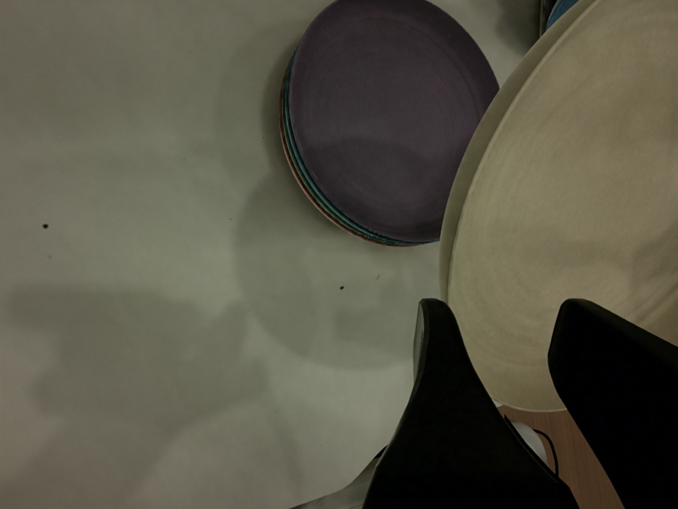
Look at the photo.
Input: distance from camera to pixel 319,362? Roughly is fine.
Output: 0.37 m
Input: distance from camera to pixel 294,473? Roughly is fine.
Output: 0.35 m
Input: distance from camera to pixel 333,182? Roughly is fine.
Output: 0.35 m
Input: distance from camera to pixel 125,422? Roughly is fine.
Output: 0.31 m
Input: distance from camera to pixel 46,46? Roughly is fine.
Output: 0.31 m
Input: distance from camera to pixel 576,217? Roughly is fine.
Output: 0.20 m
